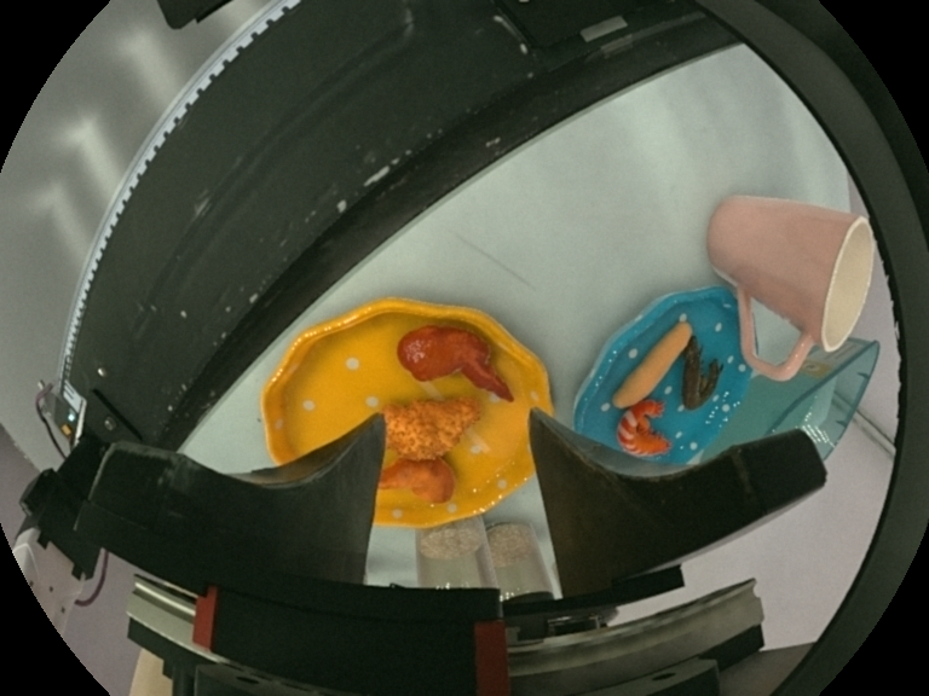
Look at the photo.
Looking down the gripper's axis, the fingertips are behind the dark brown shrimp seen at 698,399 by 5.4 centimetres.
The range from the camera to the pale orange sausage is 21.6 centimetres.
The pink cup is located 19.6 centimetres from the end effector's fingertips.
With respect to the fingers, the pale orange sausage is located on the right.
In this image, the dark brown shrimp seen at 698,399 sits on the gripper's right.
